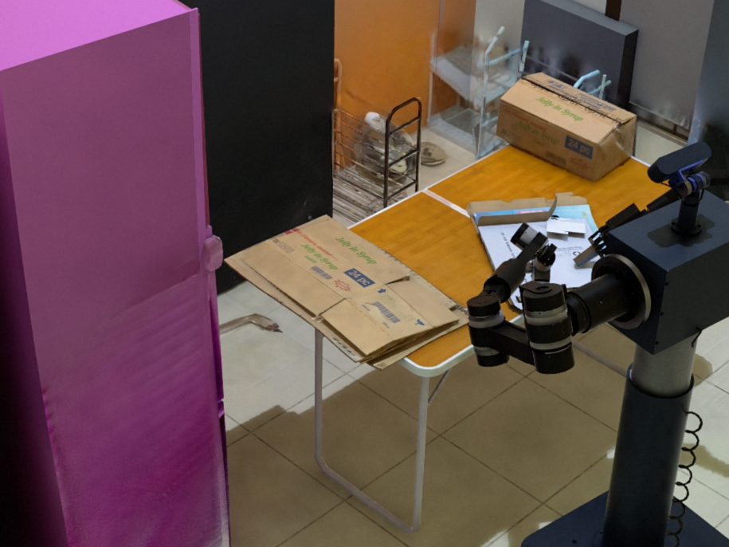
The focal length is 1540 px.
(1) What's the span of the closed brown carton at <568, 140> along its longest direction?
1) 0.4 meters
2) 0.9 meters
Solution: 1)
(2) Compared to 0.17 meters, is the closed brown carton at <568, 140> wider?
1) No
2) Yes
Solution: 2)
(3) What's the straight distance from the flattened carton at <362, 279> over to the wire shoe rack at <386, 143>?
1) 4.9 meters
2) 2.6 meters
3) 1.3 meters
4) 0.7 meters
Solution: 3)
(4) How much is the distance from the closed brown carton at <568, 140> to the bent brownish strip at <250, 316>?
1) 1.3 meters
2) 3.2 meters
3) 0.8 meters
4) 2.0 meters
Solution: 1)
(5) The closed brown carton at <568, 140> or the purple cabinet door at <213, 301>, which one's closer?
1) the purple cabinet door
2) the closed brown carton
Solution: 1)
